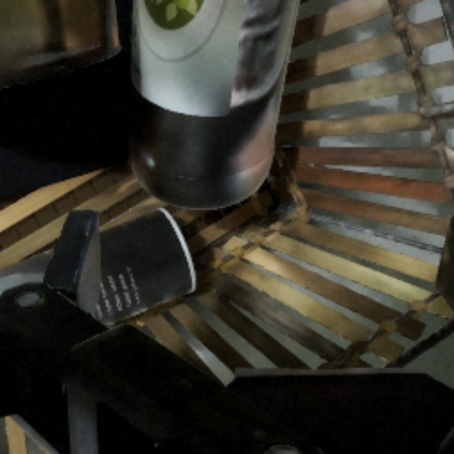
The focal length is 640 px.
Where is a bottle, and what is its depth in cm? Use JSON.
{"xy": [196, 97], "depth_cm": 21.6}
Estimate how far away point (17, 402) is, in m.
0.12
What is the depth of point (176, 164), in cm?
23.6
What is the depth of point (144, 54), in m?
0.22
